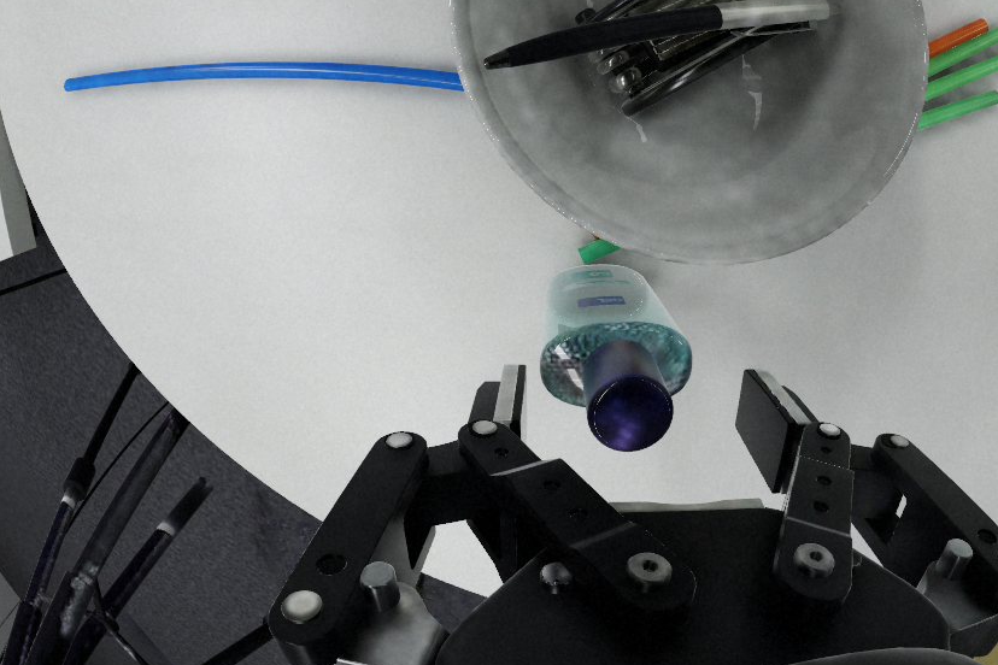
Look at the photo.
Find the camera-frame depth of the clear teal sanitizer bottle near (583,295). Depth: 192 millimeters.
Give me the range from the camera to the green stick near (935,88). Close to 184 millimeters.
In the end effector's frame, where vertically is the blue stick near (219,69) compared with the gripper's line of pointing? Jog 124 millimeters up.
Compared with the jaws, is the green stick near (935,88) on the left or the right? Right, I think.
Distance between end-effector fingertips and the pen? About 125 millimeters straight-line.
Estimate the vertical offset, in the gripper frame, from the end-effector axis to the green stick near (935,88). It's 125 millimeters up in the gripper's frame.
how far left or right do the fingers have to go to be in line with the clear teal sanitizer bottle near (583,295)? Should be 14 millimeters left.
